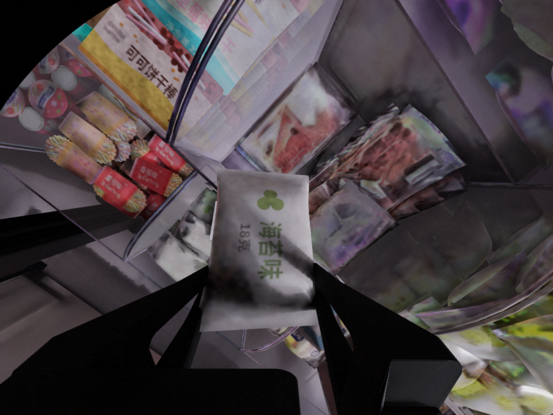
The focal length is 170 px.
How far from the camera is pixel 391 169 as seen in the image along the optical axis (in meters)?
0.240

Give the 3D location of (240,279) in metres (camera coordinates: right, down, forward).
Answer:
(-0.021, 0.042, 0.099)

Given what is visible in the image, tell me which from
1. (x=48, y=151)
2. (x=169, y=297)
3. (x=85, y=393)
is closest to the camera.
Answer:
(x=85, y=393)

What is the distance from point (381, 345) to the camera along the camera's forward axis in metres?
0.046

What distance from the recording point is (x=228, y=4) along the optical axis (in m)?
0.097

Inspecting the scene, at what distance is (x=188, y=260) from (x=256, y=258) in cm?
32.0

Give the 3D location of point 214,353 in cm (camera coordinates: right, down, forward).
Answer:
(-48.2, 113.9, 132.5)

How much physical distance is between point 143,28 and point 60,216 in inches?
28.01

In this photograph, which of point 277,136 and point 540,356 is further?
point 277,136

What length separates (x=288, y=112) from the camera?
27.1 centimetres

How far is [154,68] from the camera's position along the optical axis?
0.170 meters

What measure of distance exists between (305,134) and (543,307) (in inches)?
12.01

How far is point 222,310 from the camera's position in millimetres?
100

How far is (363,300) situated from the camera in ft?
0.225

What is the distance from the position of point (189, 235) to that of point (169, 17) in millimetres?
314

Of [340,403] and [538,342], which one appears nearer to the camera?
[340,403]

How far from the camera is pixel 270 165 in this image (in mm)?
287

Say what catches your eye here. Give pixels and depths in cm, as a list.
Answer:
- red white flat packet (331, 114): 27.2 cm
- reddish-brown packet (393, 155): 23.4 cm
- white snack packet (240, 278): 9.9 cm
- red snack package (125, 187): 36.6 cm
